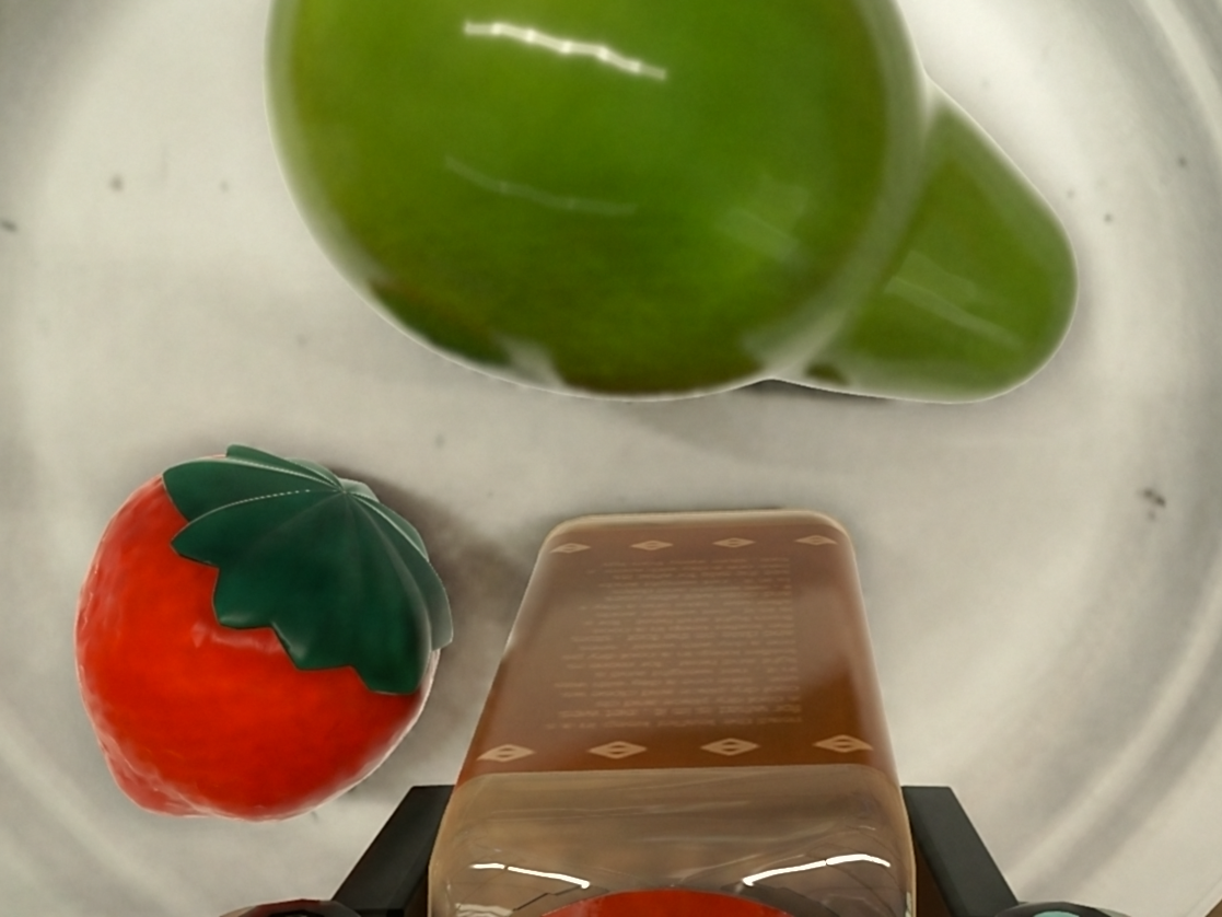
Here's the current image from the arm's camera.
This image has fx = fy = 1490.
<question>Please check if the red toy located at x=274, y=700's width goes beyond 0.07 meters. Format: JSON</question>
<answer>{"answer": false}</answer>
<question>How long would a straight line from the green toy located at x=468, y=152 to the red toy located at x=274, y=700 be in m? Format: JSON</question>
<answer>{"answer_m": 0.073}</answer>
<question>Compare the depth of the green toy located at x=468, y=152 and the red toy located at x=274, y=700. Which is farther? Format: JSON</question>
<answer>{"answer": "red toy"}</answer>
